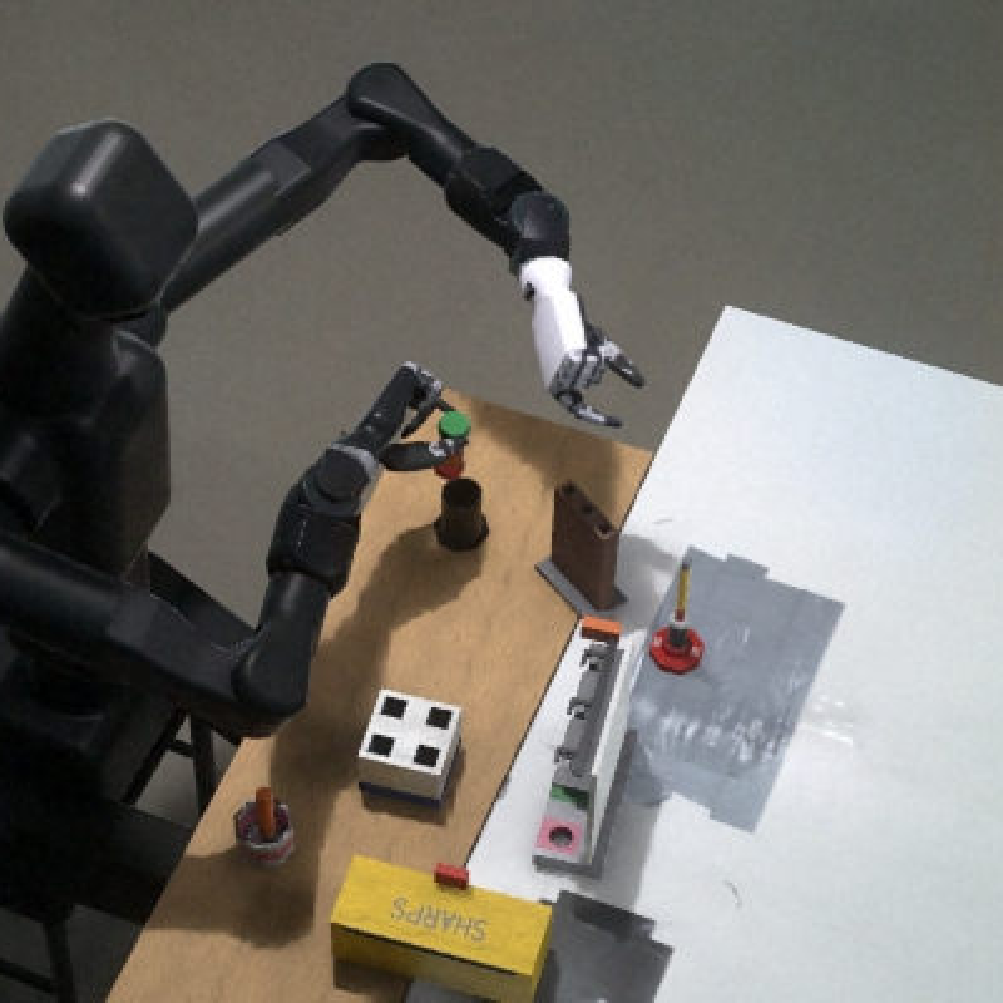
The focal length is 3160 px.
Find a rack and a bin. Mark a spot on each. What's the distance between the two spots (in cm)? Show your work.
Rack: pixel (608, 766), depth: about 327.3 cm
Bin: pixel (480, 931), depth: about 320.4 cm
Offset in the image plane: about 21.2 cm
Depth offset = 327.3 - 320.4 = 6.9 cm
Distance = sqrt(offset in the image plane^2 + depth offset^2) = sqrt(21.2^2 + 6.9^2) = 22.3 cm
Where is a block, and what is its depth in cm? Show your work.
Pixel: (409, 725)
Edges: (397, 799), (422, 697)
Size in pixels = sqrt((422 - 397)^2 + (799 - 697)^2) = 105 px
Actual size: about 11.2 cm
Depth = focal length * actual size / size in pixels = 3160 * 11.2 / 105 = 337.1 cm
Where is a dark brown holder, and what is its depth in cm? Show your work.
Pixel: (593, 537)
Edges: (551, 522), (626, 604)
Size in pixels = sqrt((626 - 551)^2 + (604 - 522)^2) = 111 px
Actual size: about 12.8 cm
Depth = focal length * actual size / size in pixels = 3160 * 12.8 / 111 = 364.4 cm
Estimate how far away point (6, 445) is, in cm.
316.8
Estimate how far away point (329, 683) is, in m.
3.488
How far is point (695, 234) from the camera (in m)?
4.873
